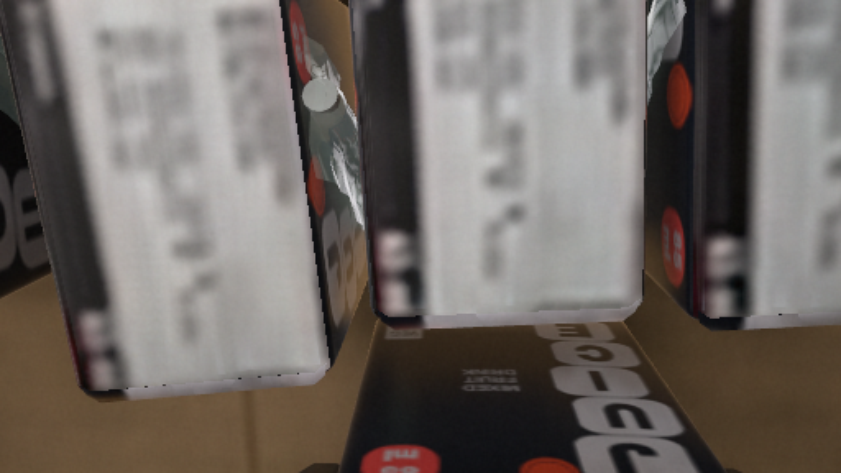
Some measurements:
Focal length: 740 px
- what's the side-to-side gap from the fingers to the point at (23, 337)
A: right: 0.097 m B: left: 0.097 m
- B
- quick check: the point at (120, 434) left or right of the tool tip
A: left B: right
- A
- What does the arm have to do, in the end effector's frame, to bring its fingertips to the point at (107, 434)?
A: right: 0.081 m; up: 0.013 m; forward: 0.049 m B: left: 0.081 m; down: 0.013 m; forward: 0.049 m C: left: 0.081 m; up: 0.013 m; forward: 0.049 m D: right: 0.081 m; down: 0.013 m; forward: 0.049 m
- B
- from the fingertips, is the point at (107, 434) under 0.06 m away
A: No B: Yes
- A
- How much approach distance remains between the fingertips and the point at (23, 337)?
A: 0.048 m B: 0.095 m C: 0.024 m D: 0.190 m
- A
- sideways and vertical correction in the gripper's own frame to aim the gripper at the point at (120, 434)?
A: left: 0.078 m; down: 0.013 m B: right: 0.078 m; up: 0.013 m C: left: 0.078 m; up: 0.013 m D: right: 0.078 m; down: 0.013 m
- A
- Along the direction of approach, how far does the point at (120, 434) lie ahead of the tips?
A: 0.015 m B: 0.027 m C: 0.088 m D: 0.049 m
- D
